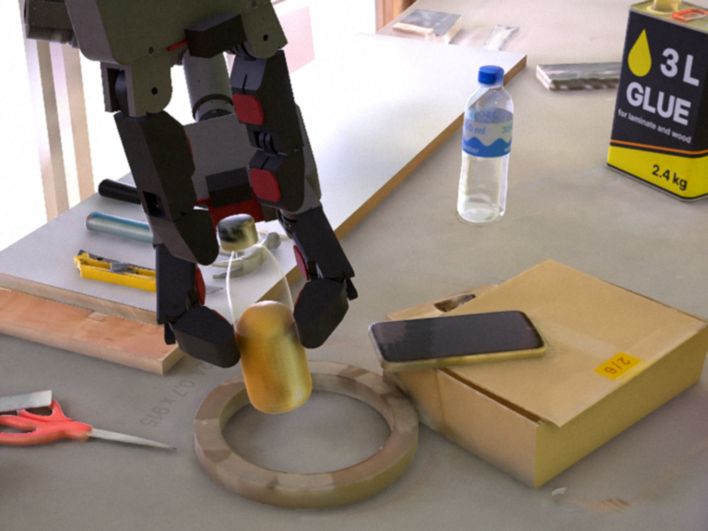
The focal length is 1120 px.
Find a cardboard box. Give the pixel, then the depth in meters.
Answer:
[624,331], 1.125 meters

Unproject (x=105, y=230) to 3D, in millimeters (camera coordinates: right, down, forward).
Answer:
(-310, -43, 1404)

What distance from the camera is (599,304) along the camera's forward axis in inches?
46.18

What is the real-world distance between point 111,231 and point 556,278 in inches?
21.86

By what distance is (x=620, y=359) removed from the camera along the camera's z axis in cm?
107.9

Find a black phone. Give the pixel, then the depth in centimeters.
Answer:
(414, 335), 109.9 centimeters

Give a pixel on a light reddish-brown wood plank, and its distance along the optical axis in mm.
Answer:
(120,348), 1187 mm

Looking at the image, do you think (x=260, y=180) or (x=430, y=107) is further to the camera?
(x=430, y=107)

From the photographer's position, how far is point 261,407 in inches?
41.36

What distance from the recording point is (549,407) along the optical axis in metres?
1.006

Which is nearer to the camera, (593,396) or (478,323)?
(593,396)

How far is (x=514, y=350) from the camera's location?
1.075 metres

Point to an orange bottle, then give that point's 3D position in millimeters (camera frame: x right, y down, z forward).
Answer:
[277,377], at (-71, 103, 1031)

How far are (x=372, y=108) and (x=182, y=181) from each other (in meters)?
0.960

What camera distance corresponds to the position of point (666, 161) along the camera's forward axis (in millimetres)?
1582

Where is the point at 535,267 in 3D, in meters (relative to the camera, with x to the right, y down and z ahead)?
(0.201, 0.003, 1.245)

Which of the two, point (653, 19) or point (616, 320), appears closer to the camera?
point (616, 320)

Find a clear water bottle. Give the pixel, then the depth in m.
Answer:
(477,166), 1.466 m

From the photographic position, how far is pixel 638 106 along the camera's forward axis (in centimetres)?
160.1

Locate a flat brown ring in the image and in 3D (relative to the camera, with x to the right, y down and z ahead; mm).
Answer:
[277, 482], at (-67, 190, 985)

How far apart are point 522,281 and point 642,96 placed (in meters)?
0.508

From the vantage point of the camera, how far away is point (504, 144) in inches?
57.27

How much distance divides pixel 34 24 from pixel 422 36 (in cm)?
98.5
